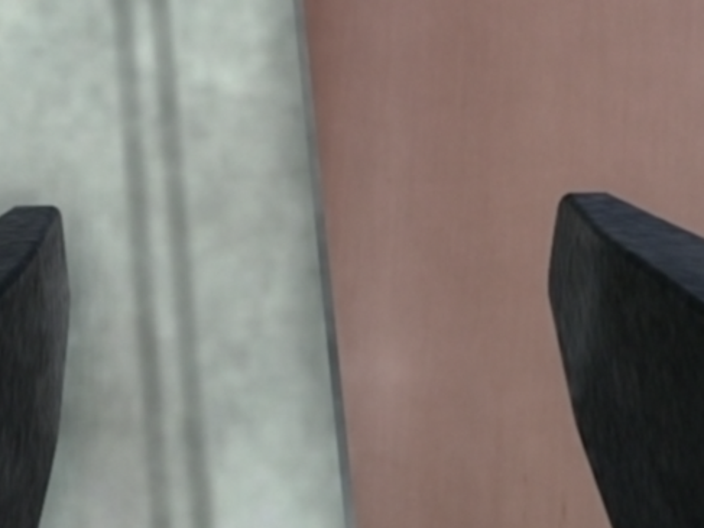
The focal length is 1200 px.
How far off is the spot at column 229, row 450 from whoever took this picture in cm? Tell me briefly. Roughly 11.6 cm.
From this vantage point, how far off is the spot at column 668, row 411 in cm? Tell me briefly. Its depth is about 8.6 cm.
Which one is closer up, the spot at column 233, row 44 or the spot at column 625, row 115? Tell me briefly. It's the spot at column 233, row 44.
